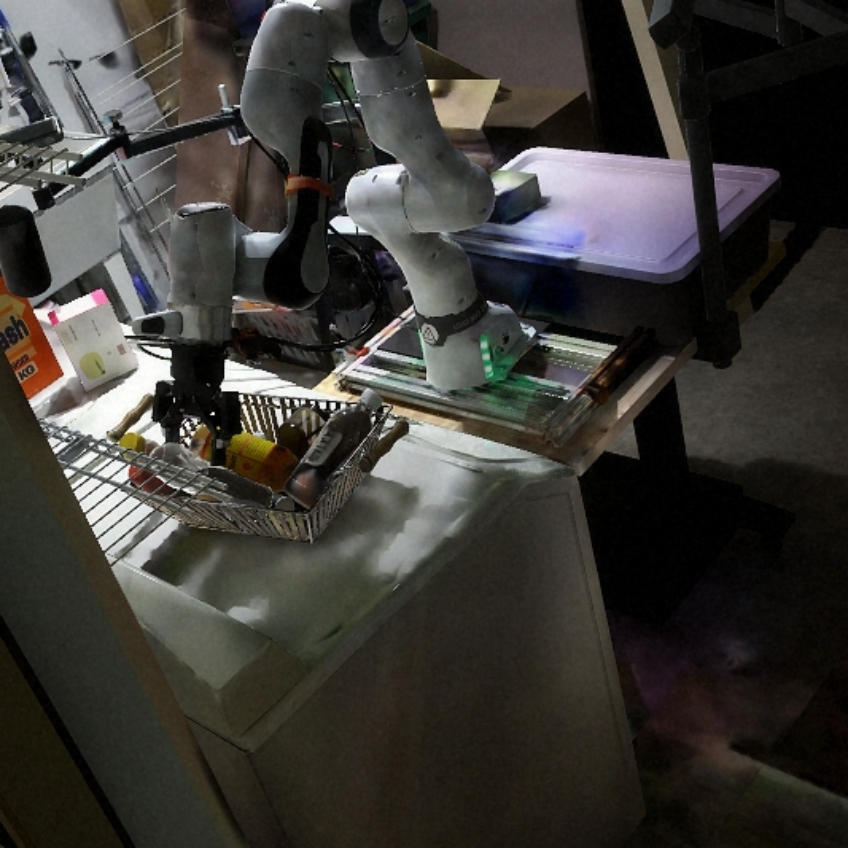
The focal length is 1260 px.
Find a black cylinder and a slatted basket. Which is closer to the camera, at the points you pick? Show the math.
Black cylinder: at (29, 258), depth ≈ 112.5 cm
Slatted basket: at (318, 521), depth ≈ 172.5 cm
Compare the depths: 112.5 < 172.5
Closer: black cylinder
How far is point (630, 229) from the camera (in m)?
2.263
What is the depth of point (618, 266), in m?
2.143
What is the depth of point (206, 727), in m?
1.538
